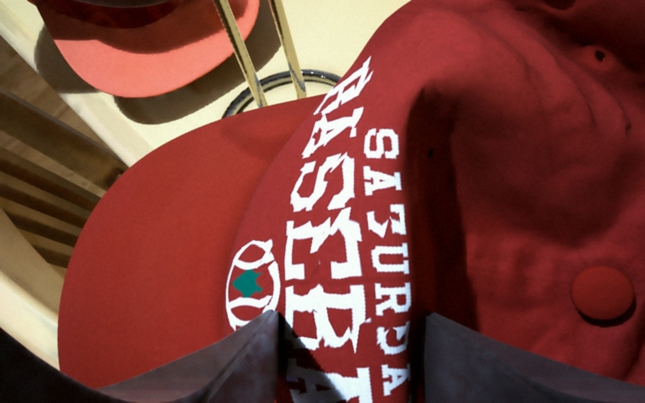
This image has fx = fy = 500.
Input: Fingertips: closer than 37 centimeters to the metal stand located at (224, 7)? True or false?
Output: True.
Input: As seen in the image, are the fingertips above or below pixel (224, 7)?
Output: Below.
